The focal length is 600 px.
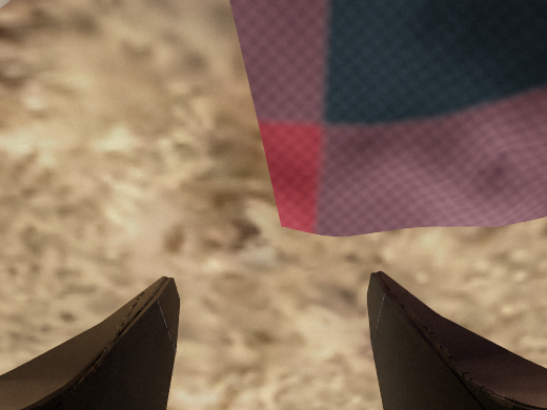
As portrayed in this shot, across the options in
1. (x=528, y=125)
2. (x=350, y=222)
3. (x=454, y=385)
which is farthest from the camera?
(x=350, y=222)

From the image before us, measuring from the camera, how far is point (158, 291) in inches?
5.22

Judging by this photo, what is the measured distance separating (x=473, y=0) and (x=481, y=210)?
0.054 meters

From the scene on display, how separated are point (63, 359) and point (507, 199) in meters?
0.114

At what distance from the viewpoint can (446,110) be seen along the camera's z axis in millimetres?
142

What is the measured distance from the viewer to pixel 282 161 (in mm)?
155

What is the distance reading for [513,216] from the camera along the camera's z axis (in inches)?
6.24

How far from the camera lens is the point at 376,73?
0.144 meters

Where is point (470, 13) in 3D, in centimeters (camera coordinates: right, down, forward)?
(4.4, -4.3, 13.4)

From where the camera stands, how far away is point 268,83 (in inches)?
5.73

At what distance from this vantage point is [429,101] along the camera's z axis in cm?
14.3

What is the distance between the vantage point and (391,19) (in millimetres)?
138

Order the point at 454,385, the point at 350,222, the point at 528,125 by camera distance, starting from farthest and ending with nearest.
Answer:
the point at 350,222
the point at 528,125
the point at 454,385

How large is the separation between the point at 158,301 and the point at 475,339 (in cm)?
6.6

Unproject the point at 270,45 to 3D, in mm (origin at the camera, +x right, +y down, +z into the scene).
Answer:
(-1, -37, 141)

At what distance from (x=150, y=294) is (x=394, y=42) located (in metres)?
0.080

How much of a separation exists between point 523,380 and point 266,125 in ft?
0.302

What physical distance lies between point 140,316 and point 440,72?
0.086 m

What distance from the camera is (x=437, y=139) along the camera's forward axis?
146 millimetres

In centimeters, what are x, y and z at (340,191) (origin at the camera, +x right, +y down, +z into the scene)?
(1.8, -0.4, 16.0)

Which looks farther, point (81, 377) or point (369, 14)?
point (369, 14)

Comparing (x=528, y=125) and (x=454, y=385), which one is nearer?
(x=454, y=385)
